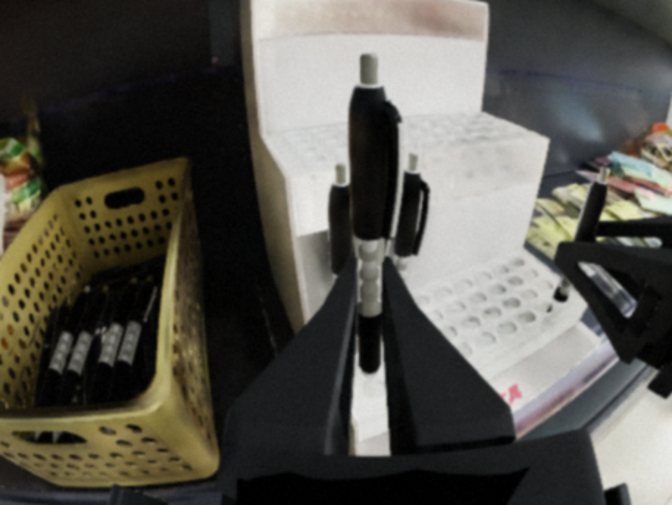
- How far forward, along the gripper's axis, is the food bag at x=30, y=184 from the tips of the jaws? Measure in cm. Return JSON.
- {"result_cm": 11.4}
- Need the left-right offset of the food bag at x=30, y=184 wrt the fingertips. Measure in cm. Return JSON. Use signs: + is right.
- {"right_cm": -34.7}
